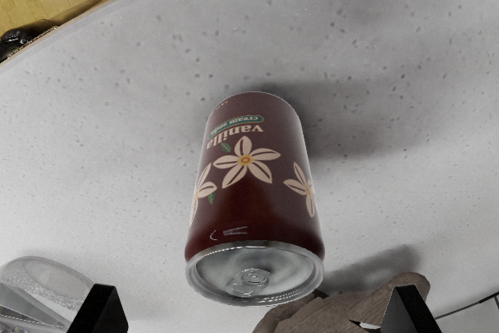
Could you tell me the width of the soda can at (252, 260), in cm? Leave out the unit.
5
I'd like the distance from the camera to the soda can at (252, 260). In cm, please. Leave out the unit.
11
